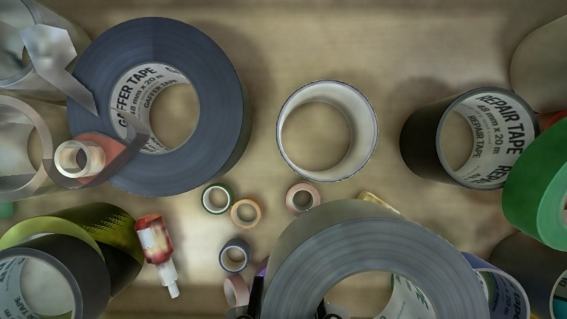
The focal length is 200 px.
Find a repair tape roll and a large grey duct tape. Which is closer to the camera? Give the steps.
Repair tape roll: at (500, 150), depth ≈ 19.0 cm
Large grey duct tape: at (315, 240), depth ≈ 11.6 cm
Depths: 11.6 < 19.0
Closer: large grey duct tape
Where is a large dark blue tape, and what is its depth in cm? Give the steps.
Position in the image: (153, 57)
Edge pixels: (100, 34), (214, 180)
Size in pixels = √((214 − 100)² + (180 − 34)²) = 185 px
Actual size ≈ 15.8 cm
Distance = focal length × actual size ÷ size in pixels = 200 × 15.8 ÷ 185 = 17.1 cm
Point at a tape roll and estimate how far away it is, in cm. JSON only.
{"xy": [346, 167], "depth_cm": 18.4}
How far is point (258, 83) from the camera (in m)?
0.220
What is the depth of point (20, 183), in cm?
20.3
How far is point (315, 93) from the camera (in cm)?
18.8
